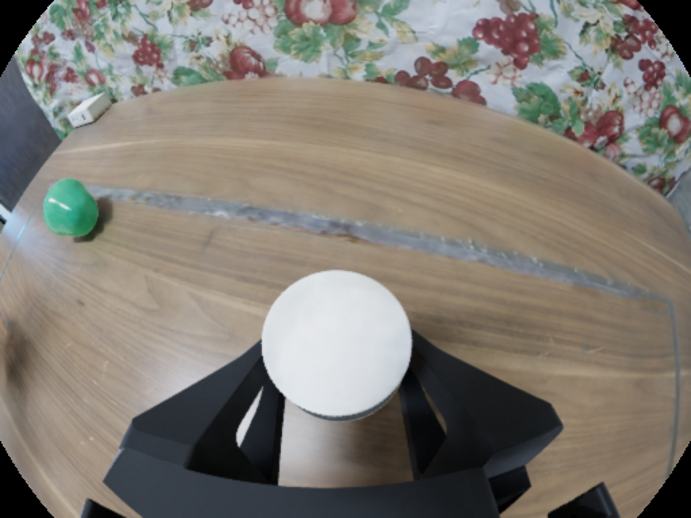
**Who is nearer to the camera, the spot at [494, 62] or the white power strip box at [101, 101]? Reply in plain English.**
The spot at [494, 62], by the look of it.

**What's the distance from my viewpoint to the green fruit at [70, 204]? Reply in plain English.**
The camera is 175mm from the green fruit at [70, 204].

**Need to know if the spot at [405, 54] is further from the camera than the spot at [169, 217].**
Yes

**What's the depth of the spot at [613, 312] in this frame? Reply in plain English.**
It's roughly 162mm from the lens.

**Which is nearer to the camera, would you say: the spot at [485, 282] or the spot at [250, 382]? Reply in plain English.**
The spot at [250, 382].

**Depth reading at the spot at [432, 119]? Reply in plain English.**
Approximately 282mm.

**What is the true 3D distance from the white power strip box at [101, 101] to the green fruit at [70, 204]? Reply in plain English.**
Estimated: 470mm.

